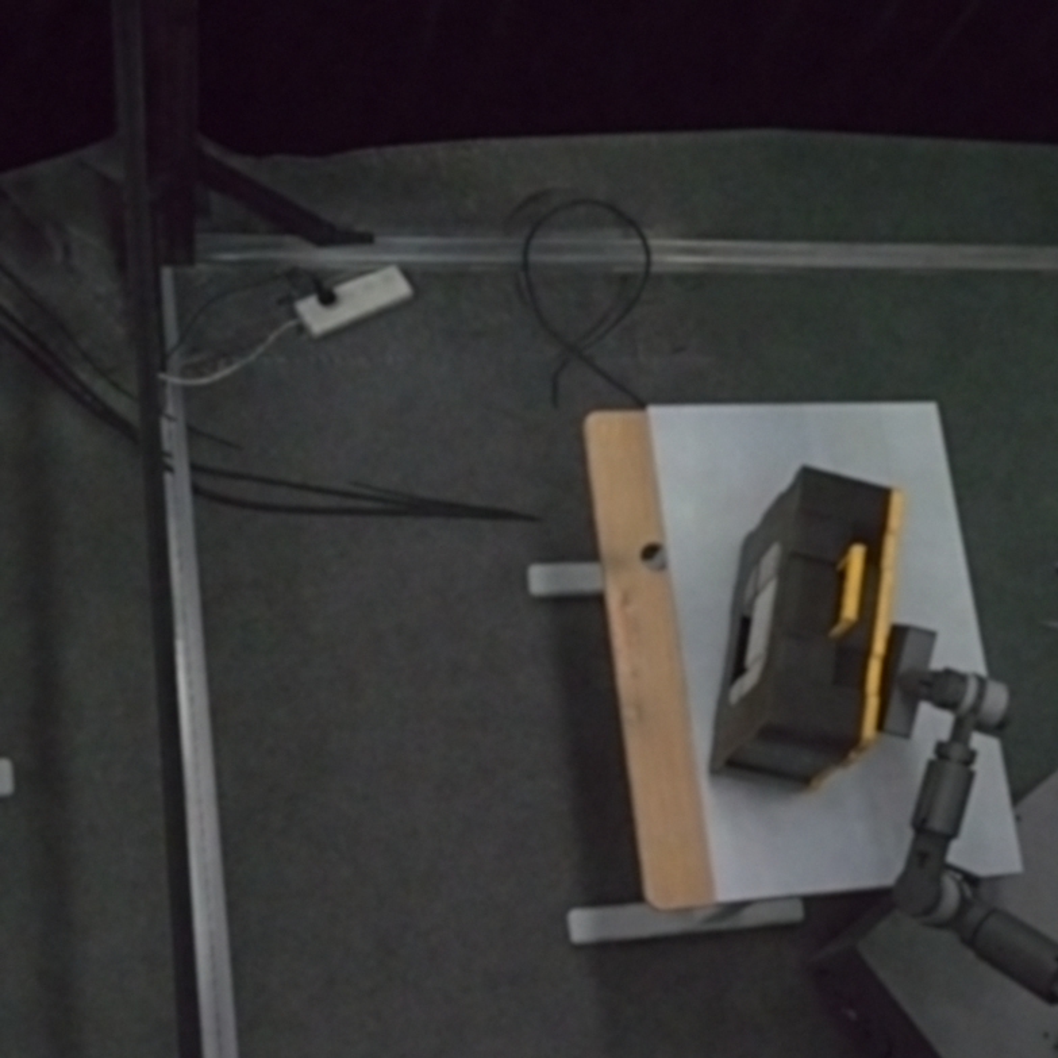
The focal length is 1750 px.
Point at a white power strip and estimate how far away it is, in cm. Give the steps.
Pixel: (342, 308)
Opposite edges: (297, 315), (399, 273)
Apparent span = √((399 − 297)² + (315 − 273)²) = 110 px
Actual span ≈ 22.1 cm
Distance = focal length × actual span ÷ apparent span = 1750 × 22.1 ÷ 110 = 351.6 cm
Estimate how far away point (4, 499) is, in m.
3.108
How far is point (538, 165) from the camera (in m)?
3.597
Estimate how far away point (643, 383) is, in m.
3.515
